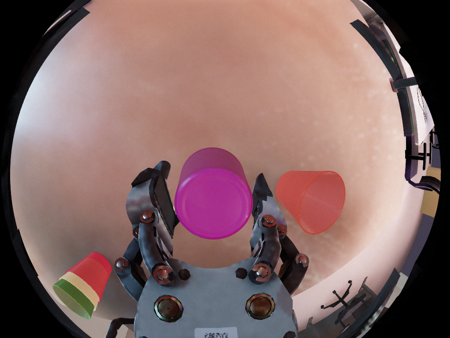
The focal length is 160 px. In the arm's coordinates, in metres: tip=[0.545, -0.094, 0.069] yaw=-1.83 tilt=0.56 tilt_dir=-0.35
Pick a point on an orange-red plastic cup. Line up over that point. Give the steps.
Orange-red plastic cup: at (303, 200)
Spot straight below the gripper: (209, 168)
Gap right in the picture ≈ 0.145 m
Gap up in the picture ≈ -0.052 m
Picture right, in the arm's axes = (cos(yaw), sin(yaw)) = (cos(-1.83), sin(-1.83)) = (-0.256, -0.967)
Picture up, in the arm's axes = (-sin(yaw), cos(yaw)) = (0.967, -0.256)
Move = gap right · picture right + gap up · picture up = 0.145 · (-0.256, -0.967) + (-0.052) · (0.967, -0.256) = (-0.087, -0.127) m
New position = tip + move = (0.545, -0.094) + (-0.087, -0.127) = (0.458, -0.221) m
Length of the move = √((-0.087)² + (-0.127)²) = 0.154 m
Lined up before the move (within 0.02 m)? 0.154 ≥ 0.02, so no
